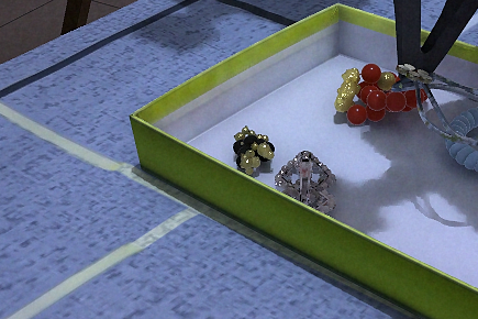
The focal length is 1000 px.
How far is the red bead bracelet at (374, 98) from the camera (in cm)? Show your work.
Actual span ≈ 2.9 cm
Endpoints: (366, 65), (380, 119)
Span in pixels = √((380 − 366)² + (119 − 65)²) = 56 px
Depth = focal length × actual span / span in pixels = 1000 × 2.9 / 56 = 51.8 cm
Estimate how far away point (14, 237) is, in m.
0.440
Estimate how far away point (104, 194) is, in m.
0.467
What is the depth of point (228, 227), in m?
0.443
